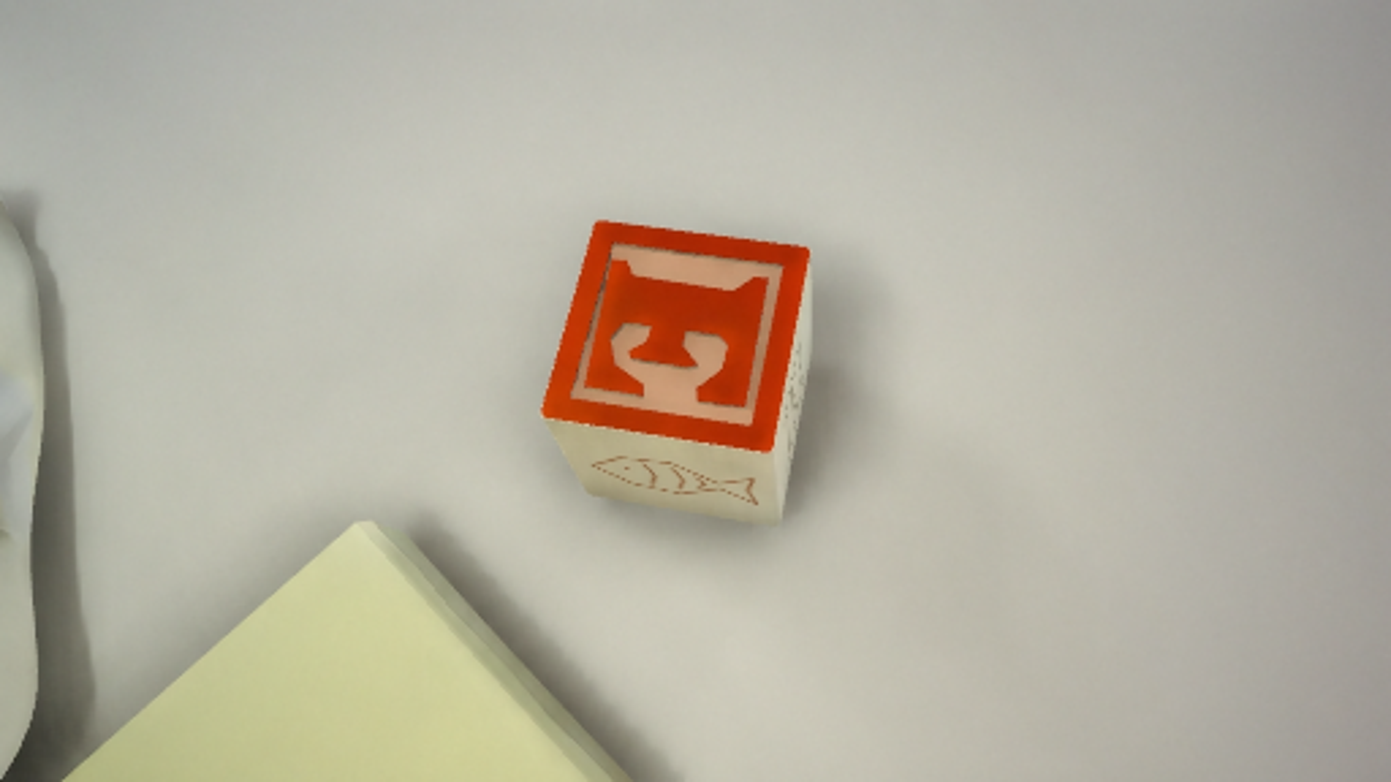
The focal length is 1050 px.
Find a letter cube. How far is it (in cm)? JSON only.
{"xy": [718, 367], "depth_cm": 13.2}
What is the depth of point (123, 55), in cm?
20.2
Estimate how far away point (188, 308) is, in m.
0.178
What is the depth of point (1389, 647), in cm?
14.1
